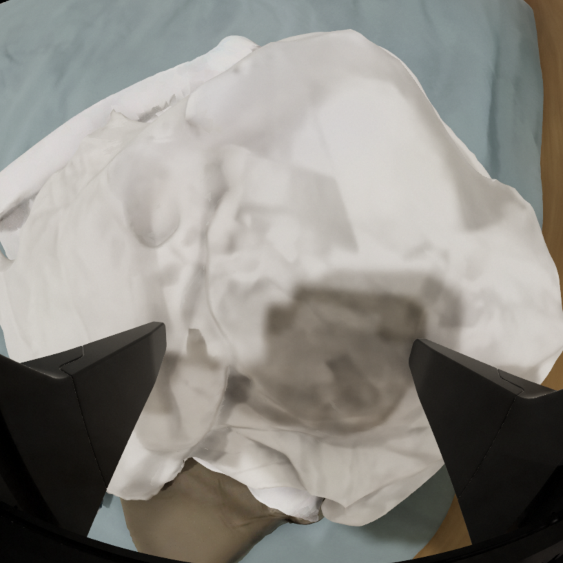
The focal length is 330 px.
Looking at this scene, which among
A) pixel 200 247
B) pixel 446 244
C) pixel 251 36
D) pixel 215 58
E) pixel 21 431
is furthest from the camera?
pixel 251 36

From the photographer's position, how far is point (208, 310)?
5.18 inches

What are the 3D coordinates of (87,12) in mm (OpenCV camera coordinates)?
(-285, -403, 314)

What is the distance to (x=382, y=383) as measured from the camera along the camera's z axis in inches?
4.74

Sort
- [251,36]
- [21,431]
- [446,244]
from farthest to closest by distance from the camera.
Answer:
1. [251,36]
2. [446,244]
3. [21,431]

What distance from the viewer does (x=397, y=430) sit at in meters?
0.14

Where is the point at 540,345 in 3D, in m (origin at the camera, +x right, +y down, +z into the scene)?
(0.111, 0.028, 0.110)

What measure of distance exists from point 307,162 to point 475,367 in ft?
0.28

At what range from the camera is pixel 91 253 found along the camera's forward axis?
0.421 feet

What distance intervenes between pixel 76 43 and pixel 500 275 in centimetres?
52.2

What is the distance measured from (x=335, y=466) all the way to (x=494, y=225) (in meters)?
0.13

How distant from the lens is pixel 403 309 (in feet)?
0.37

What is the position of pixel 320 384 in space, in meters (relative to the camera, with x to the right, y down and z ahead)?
(0.015, 0.040, 0.124)

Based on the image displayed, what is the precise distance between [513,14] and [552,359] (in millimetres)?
611

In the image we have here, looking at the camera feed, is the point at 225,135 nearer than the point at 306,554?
Yes

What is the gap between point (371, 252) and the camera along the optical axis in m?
0.11

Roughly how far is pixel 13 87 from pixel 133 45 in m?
0.18

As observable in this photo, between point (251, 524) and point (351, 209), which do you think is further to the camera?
point (251, 524)

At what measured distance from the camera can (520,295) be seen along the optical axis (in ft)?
0.36

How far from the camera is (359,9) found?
324mm

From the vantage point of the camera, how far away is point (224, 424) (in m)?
0.15

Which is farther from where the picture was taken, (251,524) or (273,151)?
(251,524)

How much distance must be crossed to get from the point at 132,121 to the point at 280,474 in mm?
234
